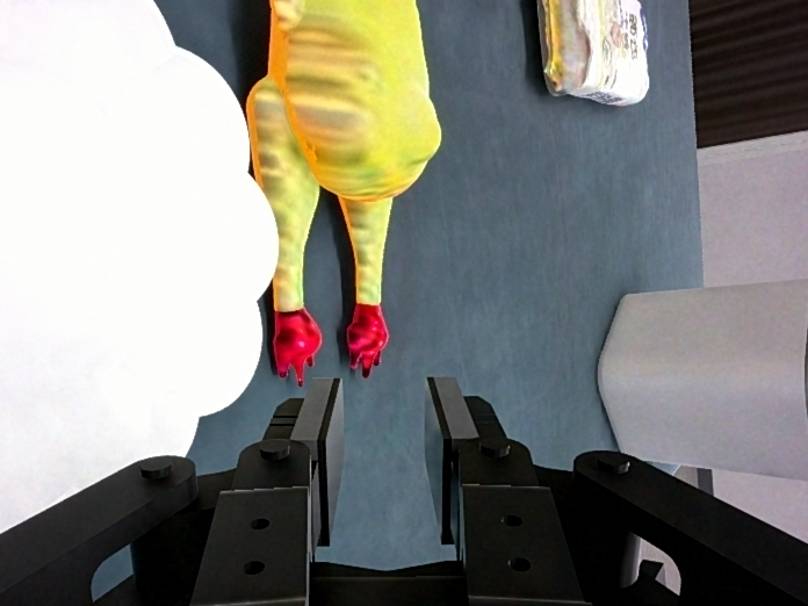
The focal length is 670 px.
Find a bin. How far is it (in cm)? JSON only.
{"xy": [744, 399], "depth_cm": 52.0}
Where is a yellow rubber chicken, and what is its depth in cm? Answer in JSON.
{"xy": [322, 99], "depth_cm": 24.5}
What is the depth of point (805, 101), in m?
1.083
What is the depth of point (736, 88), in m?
1.117
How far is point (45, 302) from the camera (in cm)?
20.5
